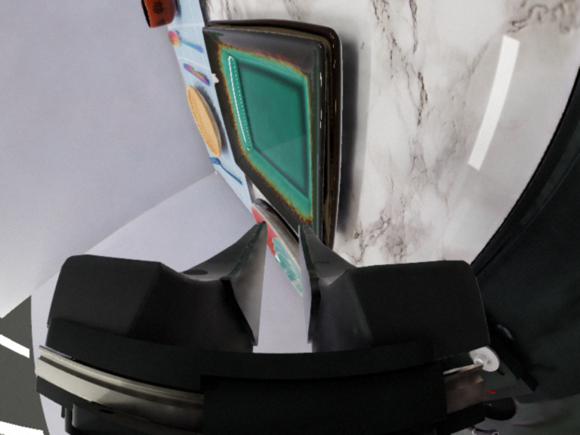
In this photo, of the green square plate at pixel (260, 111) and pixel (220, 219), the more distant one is pixel (220, 219).
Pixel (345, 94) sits 16.0 cm from the camera.
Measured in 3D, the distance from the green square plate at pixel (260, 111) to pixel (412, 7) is 19.5 cm.
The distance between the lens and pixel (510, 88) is 6.8 cm.
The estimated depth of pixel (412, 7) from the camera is 8.3 cm.
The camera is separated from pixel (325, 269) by 8.1 cm.
